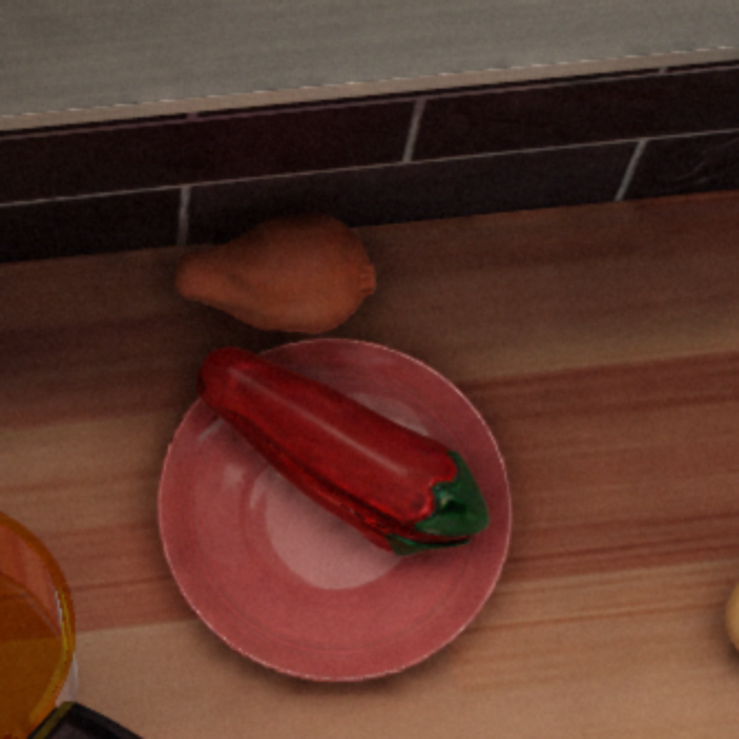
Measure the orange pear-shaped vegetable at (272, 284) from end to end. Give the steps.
Actual span ≈ 4.4 cm
Endpoints: (216, 308), (364, 247)
Apparent span = √((364 − 216)² + (308 − 247)²) = 160 px
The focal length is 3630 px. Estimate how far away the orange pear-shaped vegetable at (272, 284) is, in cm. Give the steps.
Distance from the camera = focal length × actual span ÷ apparent span = 3630 × 4.4 ÷ 160 = 99.8 cm
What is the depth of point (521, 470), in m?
1.012
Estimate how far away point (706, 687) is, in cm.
100.4
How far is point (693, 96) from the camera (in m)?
0.960
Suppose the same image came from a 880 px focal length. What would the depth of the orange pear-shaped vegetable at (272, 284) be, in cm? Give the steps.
Distance from the camera = focal length × actual span ÷ apparent span = 880 × 4.4 ÷ 160 = 24.2 cm
